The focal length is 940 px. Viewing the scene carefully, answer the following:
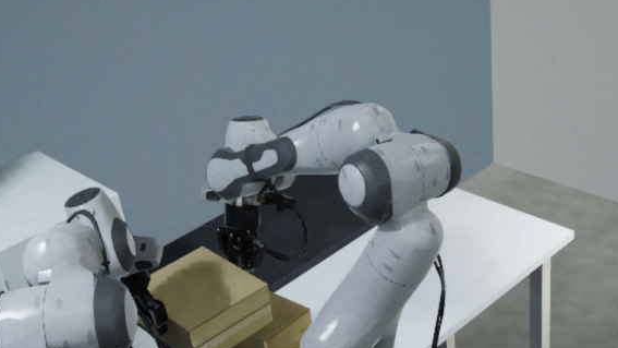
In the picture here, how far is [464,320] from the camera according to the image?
7.394 feet

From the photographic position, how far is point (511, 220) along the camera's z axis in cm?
260.2

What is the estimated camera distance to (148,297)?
1.792 meters

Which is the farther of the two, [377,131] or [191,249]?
[191,249]

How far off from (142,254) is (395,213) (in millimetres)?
523

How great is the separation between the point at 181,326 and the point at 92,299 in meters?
0.597

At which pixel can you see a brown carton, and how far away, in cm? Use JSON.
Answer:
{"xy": [198, 308], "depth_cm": 184.8}

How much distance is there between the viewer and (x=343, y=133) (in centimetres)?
154.0

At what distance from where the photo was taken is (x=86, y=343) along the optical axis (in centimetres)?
121.5

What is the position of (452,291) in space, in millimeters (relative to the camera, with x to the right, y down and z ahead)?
(359, 294, 2341)

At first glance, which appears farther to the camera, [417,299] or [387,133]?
[417,299]

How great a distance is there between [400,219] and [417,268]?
0.290 feet

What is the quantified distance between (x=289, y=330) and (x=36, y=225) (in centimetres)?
56.9

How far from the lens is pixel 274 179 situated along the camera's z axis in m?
1.792

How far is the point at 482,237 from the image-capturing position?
100.16 inches

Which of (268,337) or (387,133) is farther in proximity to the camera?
(268,337)

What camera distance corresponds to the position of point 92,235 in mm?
1364

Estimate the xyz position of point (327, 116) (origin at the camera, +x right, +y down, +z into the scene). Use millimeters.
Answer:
(32, -98, 1598)
